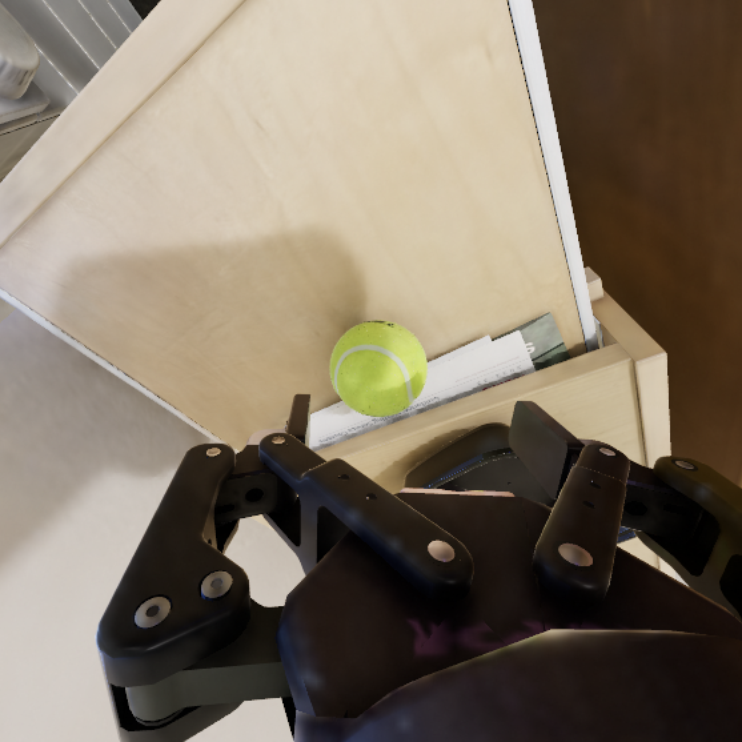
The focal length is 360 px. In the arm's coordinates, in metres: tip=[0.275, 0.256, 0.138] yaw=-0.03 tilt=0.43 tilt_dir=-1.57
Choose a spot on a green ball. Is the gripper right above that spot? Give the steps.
Green ball: at (372, 367)
Going straight down, the gripper lands at: (385, 284)
Error right in the picture ≈ -0.010 m
Error up in the picture ≈ -0.024 m
Picture right, in the arm's axes = (cos(yaw), sin(yaw)) = (cos(-0.03), sin(-0.03)) = (1.000, -0.030)
Picture up, in the arm's axes = (-sin(yaw), cos(yaw)) = (0.030, 1.000)
Move = error right * picture right + error up * picture up = -0.010 * (1.000, -0.030) + (-0.024) * (0.030, 1.000) = (-0.011, -0.024) m
Target = tip + move = (0.275, 0.256) + (-0.011, -0.024) = (0.264, 0.232) m
Length of the move = sqrt((-0.011)^2 + (-0.024)^2) = 0.026 m
Lined up (within 0.02 m)? 0.026 >= 0.02, so no
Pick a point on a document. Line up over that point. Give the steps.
Document: at (550, 349)
Going straight down, the gripper lands at: (385, 284)
Error right in the picture ≈ 0.136 m
Error up in the picture ≈ -0.052 m
Picture right, in the arm's axes = (cos(yaw), sin(yaw)) = (cos(-0.03), sin(-0.03)) = (1.000, -0.030)
Picture up, in the arm's axes = (-sin(yaw), cos(yaw)) = (0.030, 1.000)
Move = error right * picture right + error up * picture up = 0.136 * (1.000, -0.030) + (-0.052) * (0.030, 1.000) = (0.134, -0.056) m
Target = tip + move = (0.275, 0.256) + (0.134, -0.056) = (0.409, 0.200) m
Length of the move = sqrt(0.134^2 + (-0.056)^2) = 0.145 m
Lined up before the move (within 0.02 m)? 0.145 >= 0.02, so no
